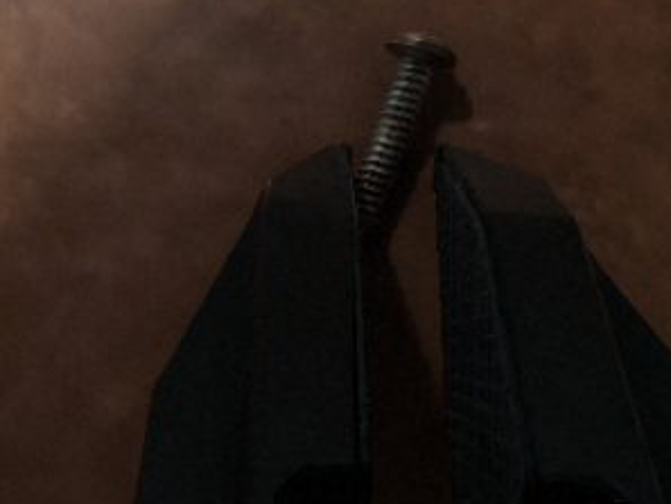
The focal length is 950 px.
### Is the metal screw at pixel [391, 145] at less than 7.5 cm from the camera?
A: Yes
B: No
B

### what's the real distance the metal screw at pixel [391, 145] to the spot at pixel [109, 385]
A: 4.1 cm
B: 6.4 cm
A

### The spot at pixel [39, 114] is less than 8 cm from camera, true?
A: Yes
B: No
B

### Is it more than 8 cm from the camera to the spot at pixel [93, 281]?
A: No
B: Yes
B

### Please report the distance between the lens and the spot at pixel [127, 109].
A: 18.2 cm
B: 3.9 cm
C: 6.5 cm
D: 10.9 cm
D

### Looking at this photo, what's the depth of the spot at pixel [109, 385]?
A: 5.6 cm
B: 3.0 cm
C: 10.5 cm
C

### Checking: how far is the spot at pixel [127, 109] from the spot at pixel [387, 181]?
A: 1.7 cm
B: 3.1 cm
B

